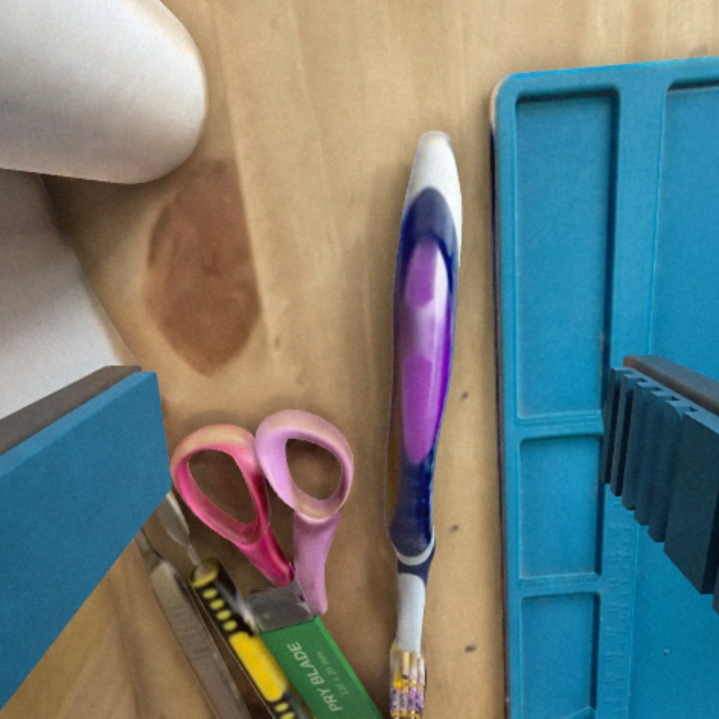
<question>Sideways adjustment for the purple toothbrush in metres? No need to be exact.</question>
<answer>0.01 m to the right</answer>
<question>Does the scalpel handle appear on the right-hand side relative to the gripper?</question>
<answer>No</answer>
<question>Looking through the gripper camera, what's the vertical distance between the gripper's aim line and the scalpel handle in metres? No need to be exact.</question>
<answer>0.11 m down</answer>
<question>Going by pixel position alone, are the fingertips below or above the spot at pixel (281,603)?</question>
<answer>Above</answer>
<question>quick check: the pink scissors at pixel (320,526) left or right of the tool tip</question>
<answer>Left</answer>
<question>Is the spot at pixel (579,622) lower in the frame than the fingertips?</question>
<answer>Yes</answer>
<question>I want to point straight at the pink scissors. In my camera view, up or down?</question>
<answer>Down</answer>
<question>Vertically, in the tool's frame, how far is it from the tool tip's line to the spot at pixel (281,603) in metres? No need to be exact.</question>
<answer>0.09 m down</answer>
